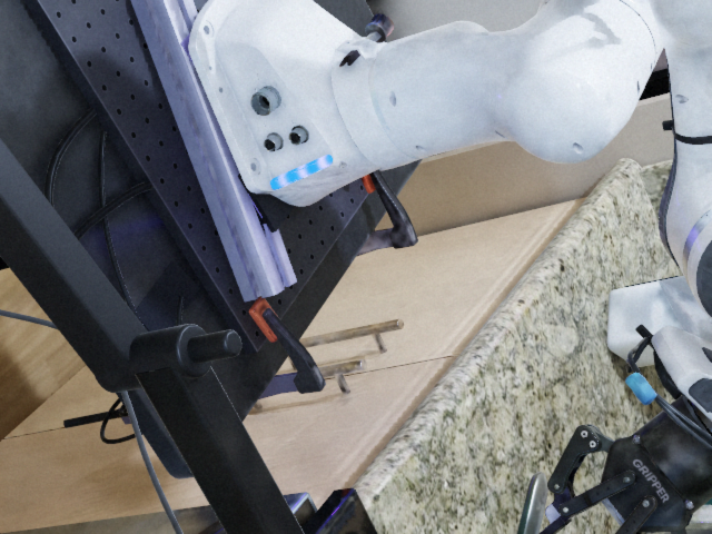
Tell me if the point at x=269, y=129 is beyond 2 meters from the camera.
No.
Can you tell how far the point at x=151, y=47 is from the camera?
1.62 meters.
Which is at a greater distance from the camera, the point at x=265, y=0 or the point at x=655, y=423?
The point at x=265, y=0.
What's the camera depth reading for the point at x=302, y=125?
1.60 meters.
